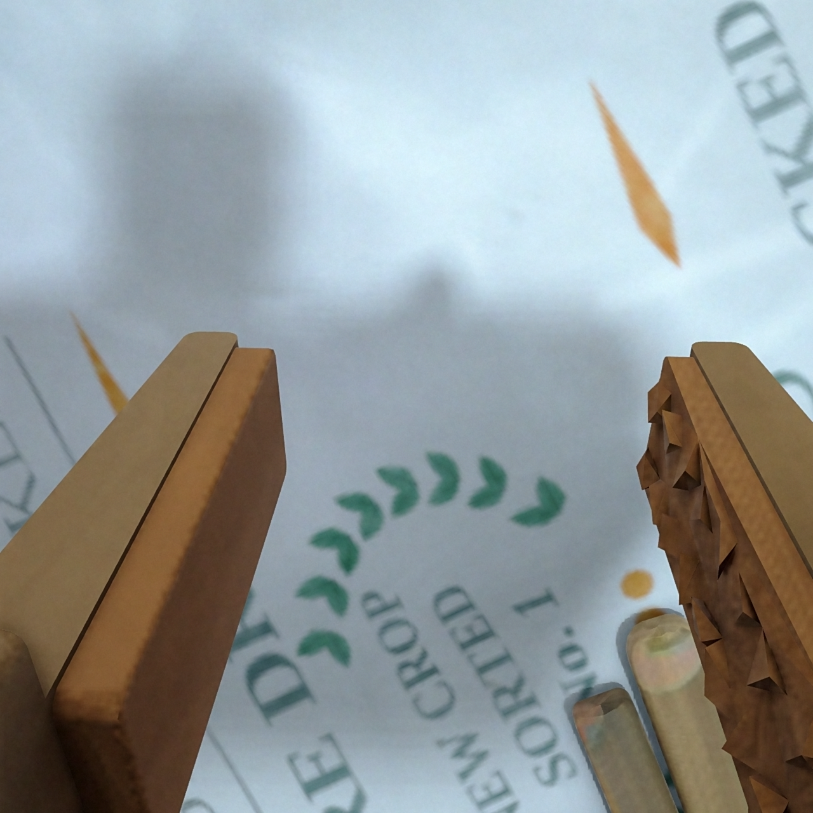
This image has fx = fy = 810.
[INFO] the brown rod seen at <641, 783> left-right offset from the fingertips: Right by 4.1 centimetres
[INFO] finger-to-surface at <375, 241> gap: 9.8 centimetres
[INFO] end effector advance needed to reach the brown rod seen at <641, 783>: 4.8 centimetres
[INFO] Euclidean distance to the surface at <564, 176> from fingertips: 10.1 centimetres
[INFO] the surface at <687, 195> lateral displacement from the fingertips: Right by 4.3 centimetres
[INFO] TCP approach offset of the surface at <687, 195>: 9.7 centimetres
